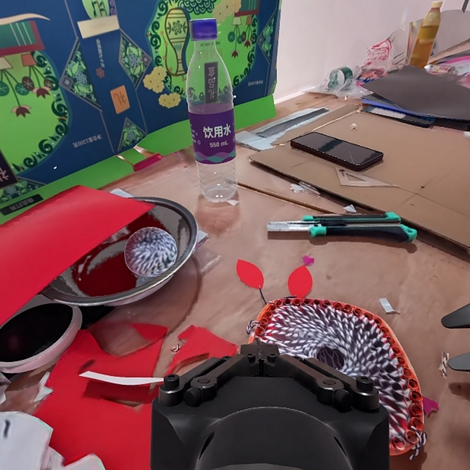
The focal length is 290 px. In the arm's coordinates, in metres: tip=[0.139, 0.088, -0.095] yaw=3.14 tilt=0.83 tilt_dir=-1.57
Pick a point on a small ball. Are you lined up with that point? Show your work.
Small ball: at (157, 251)
Where the gripper would land if it went straight down: (257, 345)
Error right in the picture ≈ -0.096 m
Error up in the picture ≈ 0.085 m
Picture right, in the arm's axes = (cos(yaw), sin(yaw)) = (cos(3.14), sin(3.14)) = (-1.000, 0.002)
Picture up, in the arm's axes = (-sin(yaw), cos(yaw)) = (-0.002, -1.000)
Move = error right * picture right + error up * picture up = -0.096 * (-1.000, 0.002) + 0.085 * (-0.002, -1.000) = (0.096, -0.085) m
Goal = tip + move = (0.139, 0.088) + (0.096, -0.085) = (0.235, 0.003) m
Distance to move = sqrt(0.096^2 + (-0.085)^2) = 0.128 m
Lined up (within 0.02 m)? 0.128 >= 0.02, so no
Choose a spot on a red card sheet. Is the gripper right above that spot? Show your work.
Red card sheet: at (26, 258)
Where the gripper would land if it went straight down: (257, 345)
Error right in the picture ≈ -0.228 m
Error up in the picture ≈ 0.078 m
Picture right, in the arm's axes = (cos(yaw), sin(yaw)) = (cos(3.14), sin(3.14)) = (-1.000, 0.002)
Picture up, in the arm's axes = (-sin(yaw), cos(yaw)) = (-0.002, -1.000)
Move = error right * picture right + error up * picture up = -0.228 * (-1.000, 0.002) + 0.078 * (-0.002, -1.000) = (0.228, -0.078) m
Goal = tip + move = (0.139, 0.088) + (0.228, -0.078) = (0.367, 0.010) m
Distance to move = sqrt(0.228^2 + (-0.078)^2) = 0.241 m
Lined up (within 0.02 m)? 0.241 >= 0.02, so no
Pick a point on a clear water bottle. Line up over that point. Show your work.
Clear water bottle: at (211, 87)
Where the gripper would land if it went straight down: (257, 345)
Error right in the picture ≈ -0.047 m
Error up in the picture ≈ 0.258 m
Picture right, in the arm's axes = (cos(yaw), sin(yaw)) = (cos(3.14), sin(3.14)) = (-1.000, 0.002)
Picture up, in the arm's axes = (-sin(yaw), cos(yaw)) = (-0.002, -1.000)
Move = error right * picture right + error up * picture up = -0.047 * (-1.000, 0.002) + 0.258 * (-0.002, -1.000) = (0.046, -0.258) m
Goal = tip + move = (0.139, 0.088) + (0.046, -0.258) = (0.185, -0.170) m
Distance to move = sqrt(0.046^2 + (-0.258)^2) = 0.262 m
Lined up to begin with (within 0.02 m)? 0.262 >= 0.02, so no
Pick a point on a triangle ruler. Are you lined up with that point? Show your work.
Triangle ruler: at (345, 181)
Where the gripper would land if it went straight down: (257, 345)
Error right in the picture ≈ 0.149 m
Error up in the picture ≈ 0.283 m
Picture right, in the arm's axes = (cos(yaw), sin(yaw)) = (cos(3.14), sin(3.14)) = (-1.000, 0.002)
Picture up, in the arm's axes = (-sin(yaw), cos(yaw)) = (-0.002, -1.000)
Move = error right * picture right + error up * picture up = 0.149 * (-1.000, 0.002) + 0.283 * (-0.002, -1.000) = (-0.150, -0.283) m
Goal = tip + move = (0.139, 0.088) + (-0.150, -0.283) = (-0.011, -0.195) m
Distance to move = sqrt((-0.150)^2 + (-0.283)^2) = 0.320 m
Lined up (within 0.02 m)? 0.320 >= 0.02, so no
